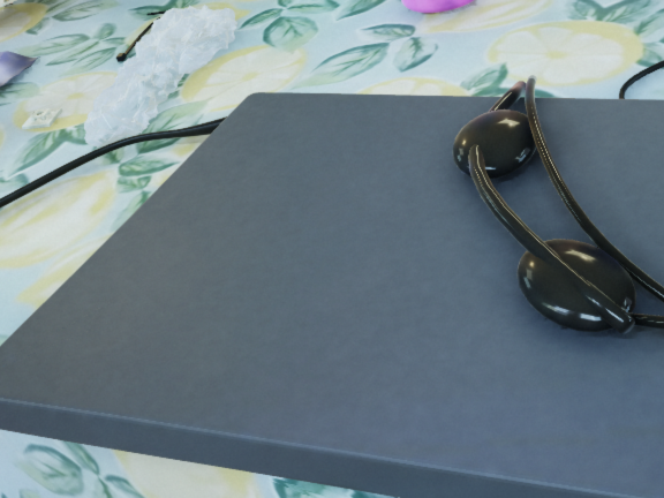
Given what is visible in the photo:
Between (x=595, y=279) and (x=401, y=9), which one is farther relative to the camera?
(x=401, y=9)

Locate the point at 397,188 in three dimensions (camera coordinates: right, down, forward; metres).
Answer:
(0.027, -0.025, 0.417)

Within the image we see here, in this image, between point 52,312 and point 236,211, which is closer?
point 52,312

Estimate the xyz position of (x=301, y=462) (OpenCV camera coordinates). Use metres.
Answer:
(-0.010, 0.067, 0.316)

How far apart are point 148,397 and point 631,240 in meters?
0.177

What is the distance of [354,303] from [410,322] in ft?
0.081

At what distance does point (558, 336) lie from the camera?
1.069 feet

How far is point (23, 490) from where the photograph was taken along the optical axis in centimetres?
48.0

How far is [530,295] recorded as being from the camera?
1.079ft

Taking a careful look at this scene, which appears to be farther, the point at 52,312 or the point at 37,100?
the point at 37,100

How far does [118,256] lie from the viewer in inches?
16.70

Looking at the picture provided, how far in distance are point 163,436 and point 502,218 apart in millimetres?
139

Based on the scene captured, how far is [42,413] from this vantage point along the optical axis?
1.169ft

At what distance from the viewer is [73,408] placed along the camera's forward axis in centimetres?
34.8

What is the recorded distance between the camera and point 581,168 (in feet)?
1.310

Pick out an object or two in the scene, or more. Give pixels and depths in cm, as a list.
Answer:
- crumpled wrapper (168,52): 59.0 cm
- small white square (47,119): 59.4 cm

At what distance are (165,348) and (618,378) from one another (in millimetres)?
158

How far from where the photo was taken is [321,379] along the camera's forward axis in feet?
1.093
